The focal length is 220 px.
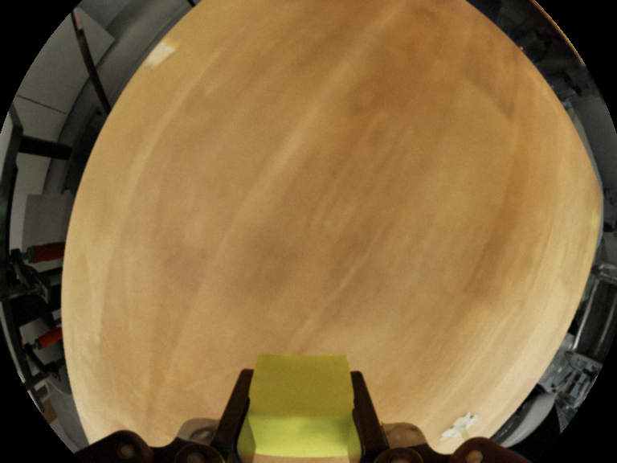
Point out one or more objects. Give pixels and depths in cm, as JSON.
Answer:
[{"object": "white peg stand", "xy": [462, 432], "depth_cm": 13.2}, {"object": "yellow block", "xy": [312, 418], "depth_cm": 4.9}]

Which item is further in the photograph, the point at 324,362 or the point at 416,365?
the point at 416,365

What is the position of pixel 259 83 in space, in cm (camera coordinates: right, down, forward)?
(-3.0, -9.1, 11.4)

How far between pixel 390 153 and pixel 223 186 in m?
0.098

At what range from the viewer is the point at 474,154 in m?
0.120

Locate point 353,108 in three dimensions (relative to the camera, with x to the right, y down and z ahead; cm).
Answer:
(2.7, -7.3, 11.7)

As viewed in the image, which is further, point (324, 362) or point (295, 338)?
point (295, 338)

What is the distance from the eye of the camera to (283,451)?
0.050m

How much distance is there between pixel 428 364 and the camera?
5.17 inches

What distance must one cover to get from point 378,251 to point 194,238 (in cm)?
10.8

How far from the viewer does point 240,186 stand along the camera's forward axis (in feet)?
0.389

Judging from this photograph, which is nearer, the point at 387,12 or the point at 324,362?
the point at 324,362

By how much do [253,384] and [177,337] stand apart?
0.100 m

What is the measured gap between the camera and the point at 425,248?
0.407ft

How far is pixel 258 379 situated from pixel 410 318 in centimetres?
10.6

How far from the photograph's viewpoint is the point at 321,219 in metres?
0.121

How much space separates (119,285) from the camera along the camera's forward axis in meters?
0.121

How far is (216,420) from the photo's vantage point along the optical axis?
4.5 centimetres
